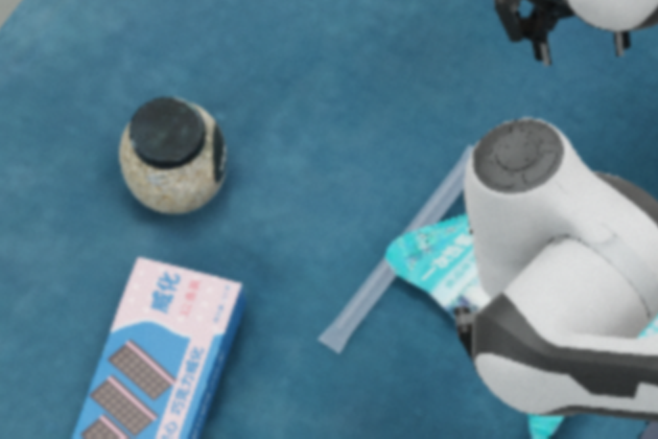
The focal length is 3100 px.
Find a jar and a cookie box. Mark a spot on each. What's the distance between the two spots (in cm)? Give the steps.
Jar: pixel (203, 174), depth ~ 276.6 cm
Cookie box: pixel (182, 325), depth ~ 271.8 cm
Offset across the image ~ 13.1 cm
Depth offset = 276.6 - 271.8 = 4.8 cm
Total distance = sqrt(offset across the image**2 + depth offset**2) = sqrt(13.1**2 + 4.8**2) = 14.0 cm
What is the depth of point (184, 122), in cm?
275.6
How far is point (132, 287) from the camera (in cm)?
273.3
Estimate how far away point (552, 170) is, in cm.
227.4
